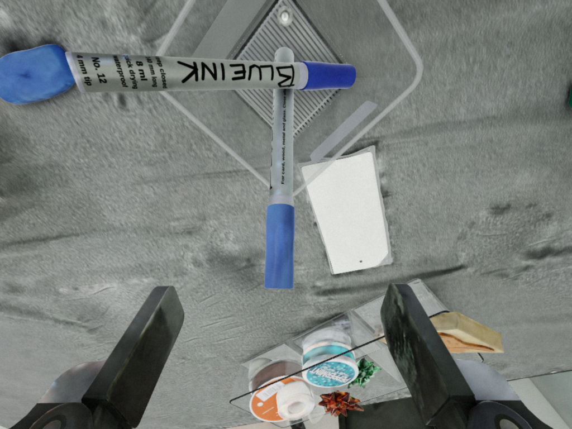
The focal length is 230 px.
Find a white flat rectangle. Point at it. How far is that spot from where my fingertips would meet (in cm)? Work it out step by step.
Where the fingertips would meet: pixel (281, 279), depth ≈ 10.6 cm
White flat rectangle: pixel (351, 214), depth ≈ 23.6 cm
Forward = object depth − fingertip depth = 23.6 − 10.6 = 13.0 cm
Right of the fingertips ≈ 6.9 cm
Down from the fingertips ≈ -2.9 cm
Total distance = √(forward² + right² + down²) = √(13.0² + 6.9² + (-2.9)²) = 15.0 cm
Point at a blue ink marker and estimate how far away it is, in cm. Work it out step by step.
Location: (206, 71)
Edges: (71, 71), (308, 81)
Apparent span = √((308 − 71)² + (81 − 71)²) = 237 px
Physical span ≈ 11.6 cm
Depth = focal length × physical span / apparent span = 230 × 11.6 / 237 = 11.3 cm
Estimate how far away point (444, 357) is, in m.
0.065
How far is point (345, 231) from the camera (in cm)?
24.6
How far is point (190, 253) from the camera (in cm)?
27.5
